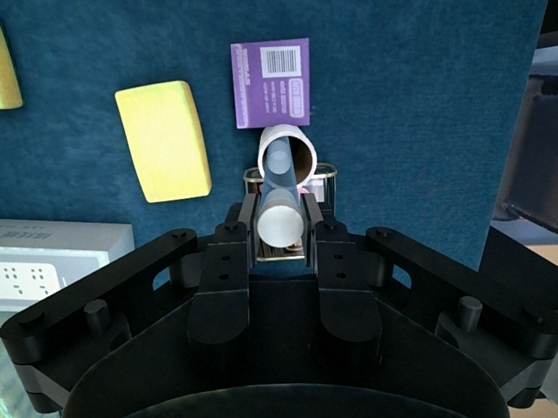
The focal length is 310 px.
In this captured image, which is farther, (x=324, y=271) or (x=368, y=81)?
(x=368, y=81)

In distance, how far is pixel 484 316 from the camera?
0.076 m

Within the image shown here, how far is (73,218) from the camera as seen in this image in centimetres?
35.3

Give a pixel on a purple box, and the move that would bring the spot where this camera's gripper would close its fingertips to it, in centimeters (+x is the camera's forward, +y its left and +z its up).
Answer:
(273, 91), offset (11.3, 0.5, 10.7)

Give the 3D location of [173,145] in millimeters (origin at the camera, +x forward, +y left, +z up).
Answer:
(292, 101, 61)

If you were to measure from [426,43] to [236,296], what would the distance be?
0.333 meters

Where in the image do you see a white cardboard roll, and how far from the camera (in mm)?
(309, 157), 261 mm

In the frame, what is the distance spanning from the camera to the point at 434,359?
0.062 meters

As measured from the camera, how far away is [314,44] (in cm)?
29.7

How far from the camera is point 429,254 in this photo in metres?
0.097

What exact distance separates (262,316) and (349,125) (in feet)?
0.946

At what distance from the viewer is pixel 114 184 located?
1.115 ft

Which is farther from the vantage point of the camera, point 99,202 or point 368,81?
point 99,202

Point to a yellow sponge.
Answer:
(157, 145)

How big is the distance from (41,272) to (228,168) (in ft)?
0.697

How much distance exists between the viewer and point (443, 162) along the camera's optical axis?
34.4cm

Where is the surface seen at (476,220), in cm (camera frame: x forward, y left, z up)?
(37.2, -24.1, -1.4)

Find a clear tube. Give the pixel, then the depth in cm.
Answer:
(273, 178), 16.8 cm

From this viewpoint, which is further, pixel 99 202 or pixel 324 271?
pixel 99 202

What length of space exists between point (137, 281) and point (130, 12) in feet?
0.970

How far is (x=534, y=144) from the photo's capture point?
46.3 centimetres
